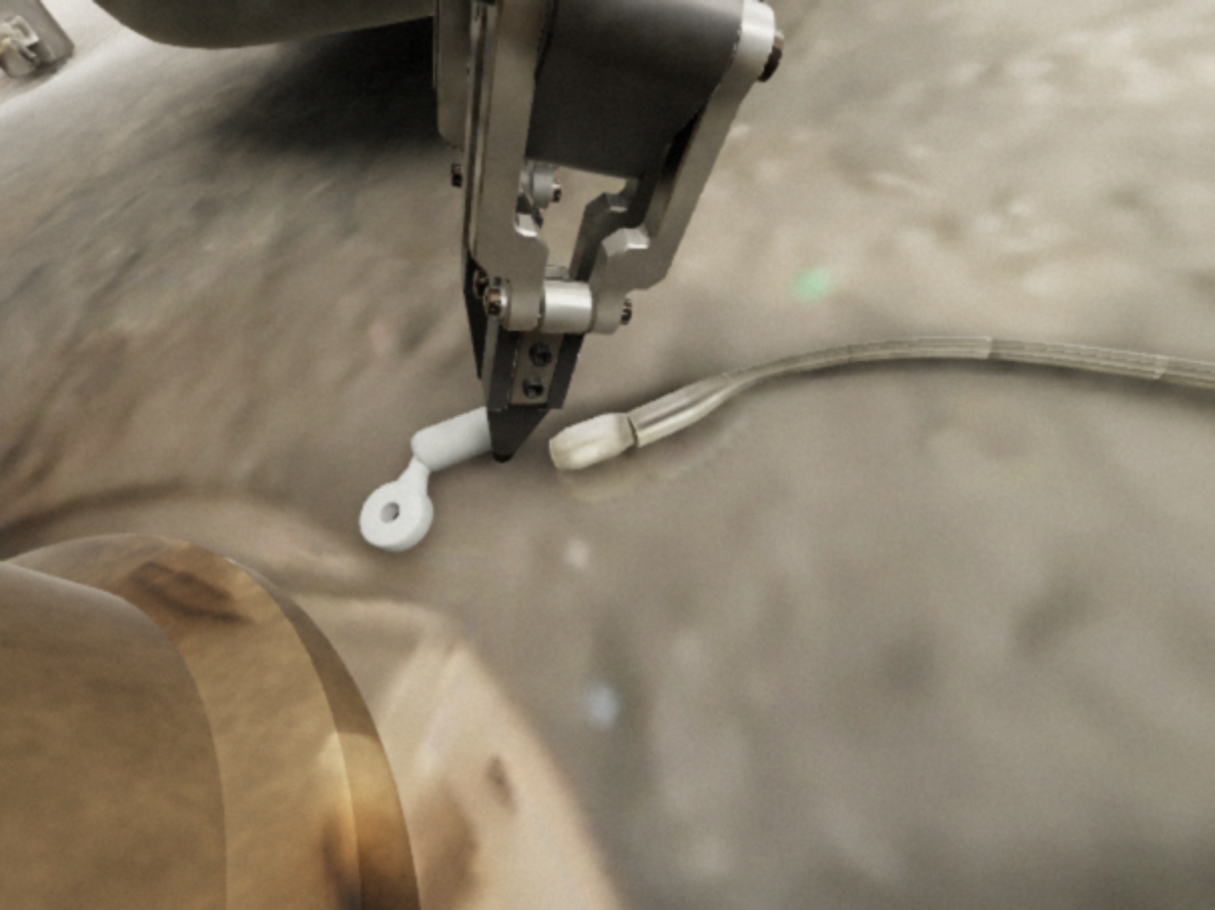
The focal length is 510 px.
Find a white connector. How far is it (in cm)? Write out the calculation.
Position in the image: (446, 435)
Endpoints: (373, 545), (478, 409)
Span in the image = sqrt((478 - 373)^2 + (545 - 409)^2) = 172 px
True span ≈ 5.5 cm
Distance from the camera = focal length * true span / span in the image = 510 * 5.5 / 172 = 16.3 cm
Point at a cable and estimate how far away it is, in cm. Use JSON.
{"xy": [610, 441], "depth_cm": 14.9}
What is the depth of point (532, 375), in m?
0.122
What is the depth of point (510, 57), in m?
0.064
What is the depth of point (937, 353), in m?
0.148
